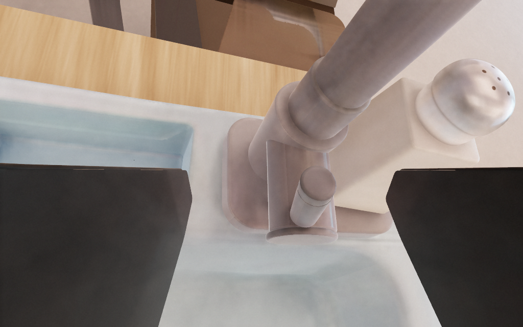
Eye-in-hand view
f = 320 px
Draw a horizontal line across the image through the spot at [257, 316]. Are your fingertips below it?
Nope.
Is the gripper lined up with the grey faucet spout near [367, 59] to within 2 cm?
nope
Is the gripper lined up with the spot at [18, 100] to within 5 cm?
nope
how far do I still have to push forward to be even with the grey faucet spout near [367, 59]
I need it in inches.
Roughly 0.5 in ahead of the tips.
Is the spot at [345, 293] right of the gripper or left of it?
I'm going with right.
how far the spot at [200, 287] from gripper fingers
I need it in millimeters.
I'd put it at 116 mm.
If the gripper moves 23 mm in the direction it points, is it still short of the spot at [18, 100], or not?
yep
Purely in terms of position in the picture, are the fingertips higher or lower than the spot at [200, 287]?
In the picture, the fingertips appear higher than the spot at [200, 287].
